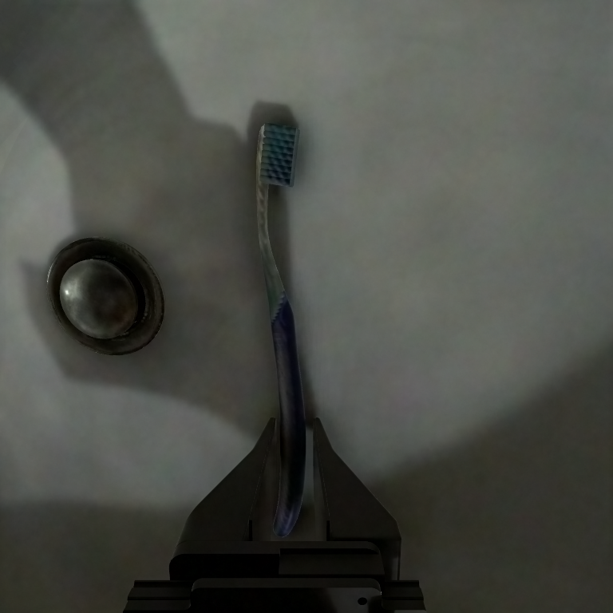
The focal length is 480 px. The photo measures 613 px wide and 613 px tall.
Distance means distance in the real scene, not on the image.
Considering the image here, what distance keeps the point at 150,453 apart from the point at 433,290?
0.162 metres

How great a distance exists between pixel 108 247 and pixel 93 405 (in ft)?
0.274

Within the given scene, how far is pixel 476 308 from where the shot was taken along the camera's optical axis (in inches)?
7.51

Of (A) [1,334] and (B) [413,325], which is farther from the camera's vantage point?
(A) [1,334]

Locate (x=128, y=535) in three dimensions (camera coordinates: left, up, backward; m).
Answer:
(0.092, -0.118, -0.248)

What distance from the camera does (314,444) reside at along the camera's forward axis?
19.8cm

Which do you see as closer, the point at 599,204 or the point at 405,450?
the point at 599,204

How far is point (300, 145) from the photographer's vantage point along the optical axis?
19.4 cm

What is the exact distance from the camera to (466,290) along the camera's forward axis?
0.191m

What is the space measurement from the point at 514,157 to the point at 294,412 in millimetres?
131

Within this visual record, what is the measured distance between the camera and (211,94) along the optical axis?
19.2 centimetres

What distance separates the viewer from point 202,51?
0.183 m

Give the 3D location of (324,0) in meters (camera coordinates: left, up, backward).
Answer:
(-0.006, 0.105, -0.166)

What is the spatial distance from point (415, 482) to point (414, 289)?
0.084 metres

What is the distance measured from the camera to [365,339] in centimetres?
20.9

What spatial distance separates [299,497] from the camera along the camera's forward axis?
0.217m

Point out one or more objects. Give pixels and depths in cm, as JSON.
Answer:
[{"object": "dark blue toothbrush", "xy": [292, 444], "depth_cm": 21.0}, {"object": "sink drain stopper", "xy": [85, 302], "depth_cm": 22.3}]

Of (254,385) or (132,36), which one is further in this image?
(254,385)
